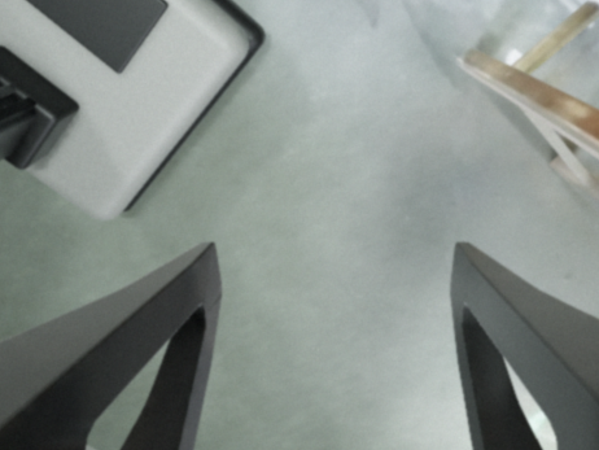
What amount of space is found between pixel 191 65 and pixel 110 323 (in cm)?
95.2

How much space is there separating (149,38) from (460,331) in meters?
0.954

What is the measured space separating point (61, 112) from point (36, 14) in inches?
6.39

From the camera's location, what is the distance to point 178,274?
0.103 m

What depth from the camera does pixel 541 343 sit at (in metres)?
0.071

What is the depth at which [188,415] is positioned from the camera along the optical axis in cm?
11.1

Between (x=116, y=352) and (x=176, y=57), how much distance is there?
3.148 ft

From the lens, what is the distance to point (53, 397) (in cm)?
6.5

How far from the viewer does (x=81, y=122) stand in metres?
1.048

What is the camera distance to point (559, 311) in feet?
0.262

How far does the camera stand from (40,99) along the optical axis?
3.161ft

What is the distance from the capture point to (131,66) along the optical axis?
992 mm

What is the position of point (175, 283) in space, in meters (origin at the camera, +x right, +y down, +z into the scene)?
(-0.021, 0.010, 0.101)

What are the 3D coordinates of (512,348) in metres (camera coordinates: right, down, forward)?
(0.032, 0.018, 0.083)

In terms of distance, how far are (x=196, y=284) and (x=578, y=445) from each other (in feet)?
0.239

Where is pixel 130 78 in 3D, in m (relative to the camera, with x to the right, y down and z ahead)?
(-0.284, -0.249, 1.001)

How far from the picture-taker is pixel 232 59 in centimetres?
97.6
